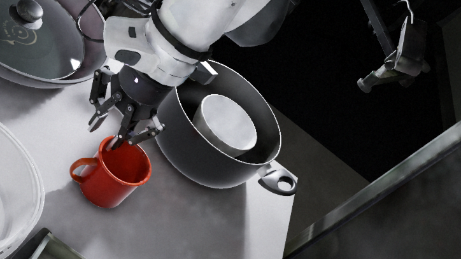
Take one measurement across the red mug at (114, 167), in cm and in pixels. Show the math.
Physical size ≈ 11.5 cm
Endpoints: (82, 193), (141, 148)
Size in the image = √((141 - 82)² + (193 - 148)²) = 74 px
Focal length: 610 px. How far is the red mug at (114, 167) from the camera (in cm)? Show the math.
Depth = focal length × physical size / size in the image = 610 × 11.5 / 74 = 94.8 cm
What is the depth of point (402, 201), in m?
1.05
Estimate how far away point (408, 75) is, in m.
1.27
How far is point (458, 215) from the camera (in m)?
0.90
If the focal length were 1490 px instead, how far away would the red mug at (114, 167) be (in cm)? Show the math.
Depth = focal length × physical size / size in the image = 1490 × 11.5 / 74 = 231.6 cm
